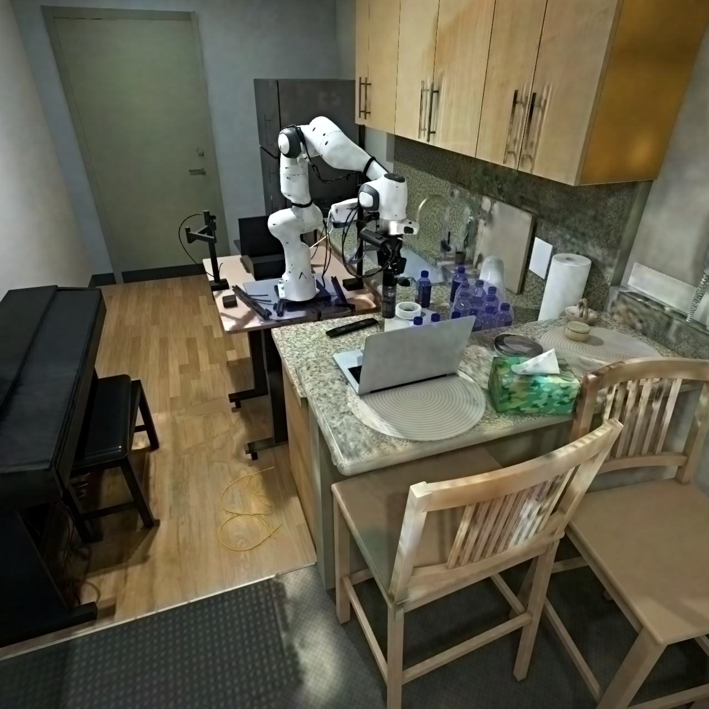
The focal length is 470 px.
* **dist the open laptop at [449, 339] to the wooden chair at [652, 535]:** 0.8 metres
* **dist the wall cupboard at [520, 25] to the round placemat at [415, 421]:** 1.3 metres
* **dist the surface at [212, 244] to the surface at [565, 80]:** 1.5 metres
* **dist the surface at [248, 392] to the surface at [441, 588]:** 1.9 metres
